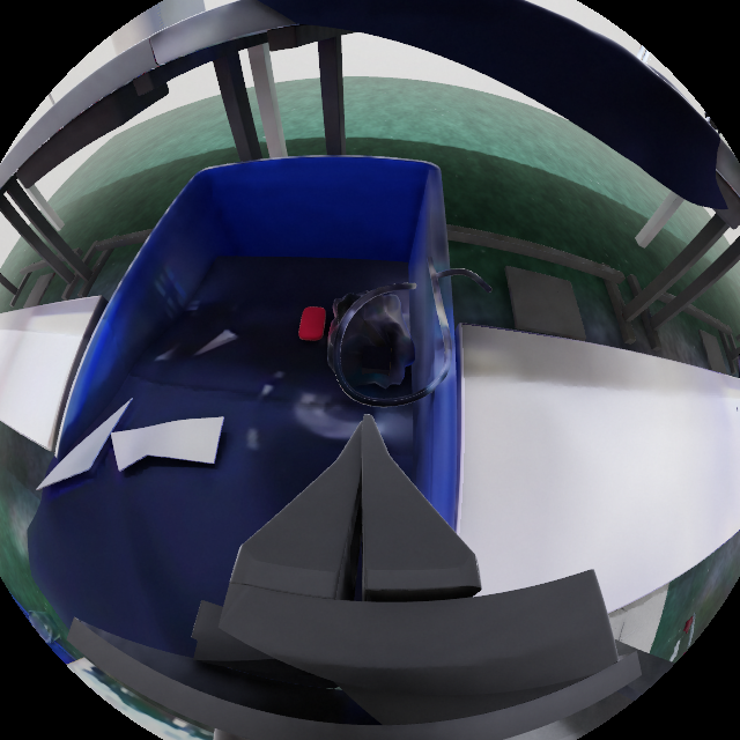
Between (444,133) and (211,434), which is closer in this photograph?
(211,434)

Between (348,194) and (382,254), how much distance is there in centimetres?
15.5

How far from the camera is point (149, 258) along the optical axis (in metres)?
0.32

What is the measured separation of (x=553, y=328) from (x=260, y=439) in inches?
30.77

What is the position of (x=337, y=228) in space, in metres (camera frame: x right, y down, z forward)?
(-0.063, -0.269, 0.508)

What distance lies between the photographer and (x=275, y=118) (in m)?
0.79

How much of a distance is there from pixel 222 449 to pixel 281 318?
22.0 cm

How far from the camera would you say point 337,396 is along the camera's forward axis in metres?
0.31

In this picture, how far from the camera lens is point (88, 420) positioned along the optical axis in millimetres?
235

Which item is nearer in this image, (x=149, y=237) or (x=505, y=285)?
(x=149, y=237)

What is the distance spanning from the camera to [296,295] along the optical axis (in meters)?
0.44

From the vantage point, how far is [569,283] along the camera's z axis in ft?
2.53

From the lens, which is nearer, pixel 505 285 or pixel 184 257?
pixel 184 257

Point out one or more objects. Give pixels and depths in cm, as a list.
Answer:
- large navy fabric panel (561, 103): 13.2 cm
- white strip (174, 434): 23.7 cm

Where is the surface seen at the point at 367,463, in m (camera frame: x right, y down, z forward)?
(-0.001, 0.024, 0.073)

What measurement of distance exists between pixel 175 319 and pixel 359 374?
0.34m

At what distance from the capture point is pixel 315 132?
1.25 metres

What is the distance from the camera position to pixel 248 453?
24.8cm
